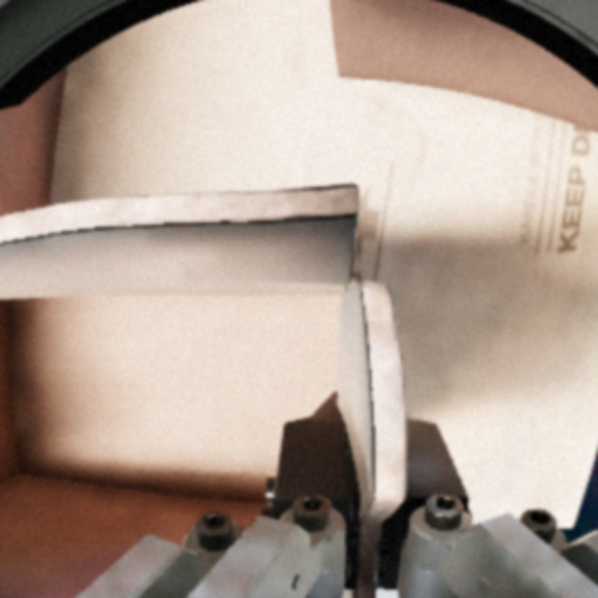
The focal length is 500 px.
From this vantage point, how far off is the spot at pixel x=456, y=391 in inches? Return JSON.
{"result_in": 14.6}
Along the viewing direction, how far away is the spot at pixel x=299, y=183 in inches? Return JSON.
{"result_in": 14.6}
As seen in the photo, which lies farther from the camera: the spot at pixel x=26, y=437 or the spot at pixel x=429, y=252? Return JSON.
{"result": "spot at pixel x=429, y=252"}
From this vantage point, how far off is the spot at pixel x=575, y=351 in inches? Return JSON.
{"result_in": 14.0}
Camera-to-spot at pixel x=250, y=40 range in inches? Return JSON.
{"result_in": 14.3}
Quick one: depth of the spot at pixel x=521, y=24 in inches? Return JSON.
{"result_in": 0.6}
